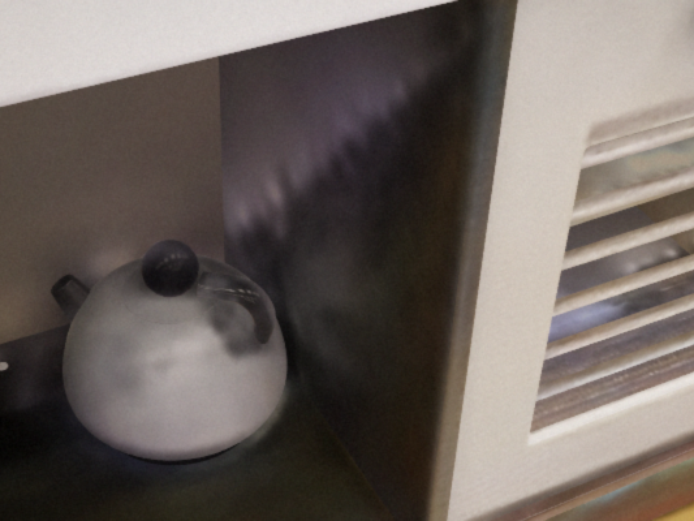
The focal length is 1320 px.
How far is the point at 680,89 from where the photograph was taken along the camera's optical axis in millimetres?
595

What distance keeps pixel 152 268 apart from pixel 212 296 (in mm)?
36

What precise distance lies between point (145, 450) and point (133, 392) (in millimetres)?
37

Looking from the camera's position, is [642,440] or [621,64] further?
[642,440]

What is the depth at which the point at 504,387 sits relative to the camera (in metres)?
0.673

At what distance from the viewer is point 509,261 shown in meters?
0.613

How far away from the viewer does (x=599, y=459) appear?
76.1 centimetres

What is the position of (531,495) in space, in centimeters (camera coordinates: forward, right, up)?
(75.1, 10.5, -13.3)

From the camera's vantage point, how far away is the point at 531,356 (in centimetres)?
66.8

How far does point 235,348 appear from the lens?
28.83 inches

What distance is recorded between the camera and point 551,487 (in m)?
0.756

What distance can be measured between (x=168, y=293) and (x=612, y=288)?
0.788 ft

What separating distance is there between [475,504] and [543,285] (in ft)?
0.508

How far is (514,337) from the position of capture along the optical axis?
2.138 ft

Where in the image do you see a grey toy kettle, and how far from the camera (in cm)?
(215, 404), 72.9 cm

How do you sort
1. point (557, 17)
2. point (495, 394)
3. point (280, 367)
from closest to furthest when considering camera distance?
point (557, 17)
point (495, 394)
point (280, 367)

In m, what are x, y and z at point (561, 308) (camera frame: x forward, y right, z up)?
(0.667, 0.108, -0.024)

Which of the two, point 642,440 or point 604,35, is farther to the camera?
point 642,440
